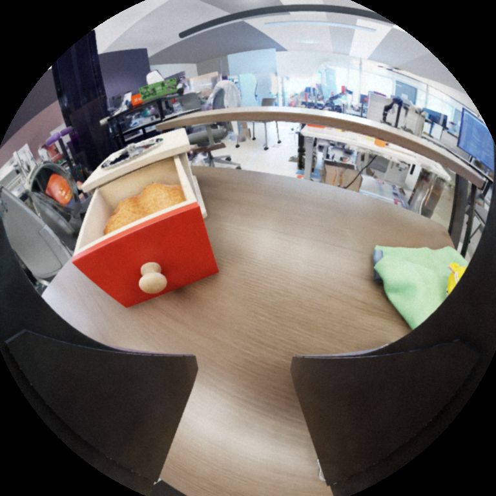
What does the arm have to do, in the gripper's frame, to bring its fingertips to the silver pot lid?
left 0.147 metres, up 0.166 metres, forward 0.133 metres
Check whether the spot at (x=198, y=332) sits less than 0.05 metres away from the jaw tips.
no
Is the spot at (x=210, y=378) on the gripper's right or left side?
left
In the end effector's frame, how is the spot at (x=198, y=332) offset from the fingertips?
left 0.041 metres, down 0.023 metres, forward 0.059 metres
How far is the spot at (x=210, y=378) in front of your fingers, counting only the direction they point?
0.025 metres
